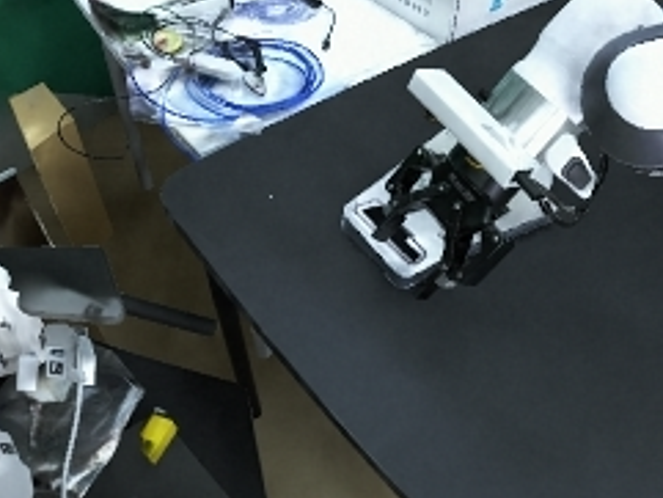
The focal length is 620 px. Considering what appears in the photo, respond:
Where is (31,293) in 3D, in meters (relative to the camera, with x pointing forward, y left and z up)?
(0.758, 0.399, -0.064)

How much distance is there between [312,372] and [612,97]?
382 millimetres

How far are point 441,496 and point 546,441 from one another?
0.386ft

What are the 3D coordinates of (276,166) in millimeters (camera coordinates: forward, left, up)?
(785, 71, 105)

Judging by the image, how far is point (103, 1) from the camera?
1.004 metres

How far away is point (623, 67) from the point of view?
1.234 feet

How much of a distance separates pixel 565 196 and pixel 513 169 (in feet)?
1.171

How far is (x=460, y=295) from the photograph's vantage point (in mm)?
665

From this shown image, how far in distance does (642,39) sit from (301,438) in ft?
3.698

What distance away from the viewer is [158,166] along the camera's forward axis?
182.0 cm

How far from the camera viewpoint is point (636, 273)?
68.0 centimetres

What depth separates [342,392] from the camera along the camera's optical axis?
0.595m

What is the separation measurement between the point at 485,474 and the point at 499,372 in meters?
0.111

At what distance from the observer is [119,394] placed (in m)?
0.819

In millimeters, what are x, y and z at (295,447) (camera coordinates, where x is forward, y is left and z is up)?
(1299, 79, -431)

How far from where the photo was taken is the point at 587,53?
1.533 ft

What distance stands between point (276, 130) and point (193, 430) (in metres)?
0.428

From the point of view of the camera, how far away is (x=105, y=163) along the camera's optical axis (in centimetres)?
182.6
